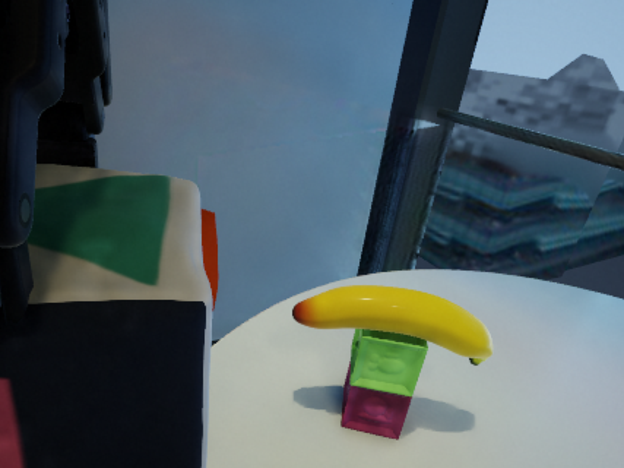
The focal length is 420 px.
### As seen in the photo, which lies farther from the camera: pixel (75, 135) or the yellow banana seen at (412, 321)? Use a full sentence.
Of pixel (75, 135) and the yellow banana seen at (412, 321), the one farther from the camera is the yellow banana seen at (412, 321).

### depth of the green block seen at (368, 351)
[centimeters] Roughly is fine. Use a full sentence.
The depth of the green block seen at (368, 351) is 35 centimeters.

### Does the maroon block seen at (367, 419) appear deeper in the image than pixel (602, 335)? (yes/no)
No.

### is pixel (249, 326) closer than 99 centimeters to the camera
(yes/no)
Yes.

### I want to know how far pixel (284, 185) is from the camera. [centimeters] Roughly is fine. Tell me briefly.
The scene depth at pixel (284, 185) is 142 centimeters.

